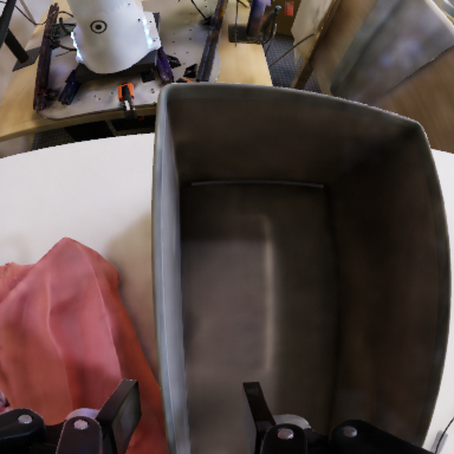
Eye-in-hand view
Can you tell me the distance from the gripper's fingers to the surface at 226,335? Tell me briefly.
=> The surface at 226,335 sits 10.6 cm from the gripper's fingertips.
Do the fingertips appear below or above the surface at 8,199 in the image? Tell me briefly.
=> In the image, the fingertips are below the surface at 8,199.
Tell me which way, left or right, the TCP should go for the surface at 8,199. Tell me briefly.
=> The surface at 8,199 lies to the gripper's left.
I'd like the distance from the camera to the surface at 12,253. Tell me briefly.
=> The surface at 12,253 sits 21.0 cm from the camera.
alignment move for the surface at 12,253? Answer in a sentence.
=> Pointing the fingers straight at the surface at 12,253 calls for a shift of 19.6 cm left and 6.7 cm up.
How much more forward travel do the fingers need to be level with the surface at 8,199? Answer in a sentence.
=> In the pointing direction, the distance still to close between the jaws and the surface at 8,199 is 10.6 cm.
